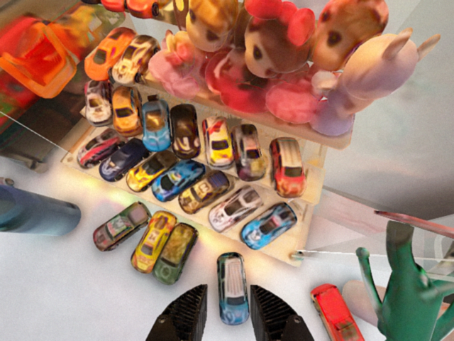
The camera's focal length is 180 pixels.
Are the gripper fingertips closer than 21 cm to the dark red toy car seen at x=115, y=235?
Yes
Are the gripper fingertips closer than 4 cm to the green toy car seen at x=167, y=267?
No
Are the gripper fingertips closer than 3.2 cm to the whitish racer seen at x=230, y=216?
No
Are the gripper fingertips closer than 27 cm to the toy car seen at x=249, y=156?
Yes
Are the gripper fingertips closer than 21 cm to point x=206, y=145?
Yes
Are the gripper fingertips closer than 7 cm to point x=189, y=146?
No
